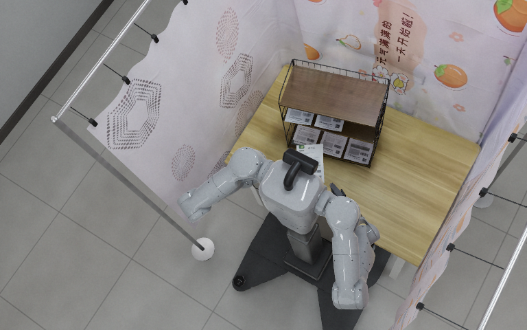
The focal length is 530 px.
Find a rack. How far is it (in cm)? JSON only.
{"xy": [301, 92], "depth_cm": 209.0}
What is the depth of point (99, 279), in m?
3.153
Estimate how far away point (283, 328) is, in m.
2.901
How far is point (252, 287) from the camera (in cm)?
296.4
